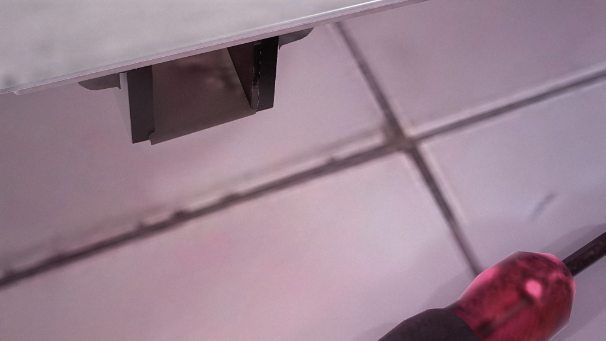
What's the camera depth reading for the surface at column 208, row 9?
22.5 centimetres.
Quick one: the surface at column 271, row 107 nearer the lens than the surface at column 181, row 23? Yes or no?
No.
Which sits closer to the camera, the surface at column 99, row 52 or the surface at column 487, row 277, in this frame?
The surface at column 99, row 52.
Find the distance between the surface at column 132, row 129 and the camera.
41.1 centimetres.
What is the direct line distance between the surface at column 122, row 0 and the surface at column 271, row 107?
20.3 centimetres.
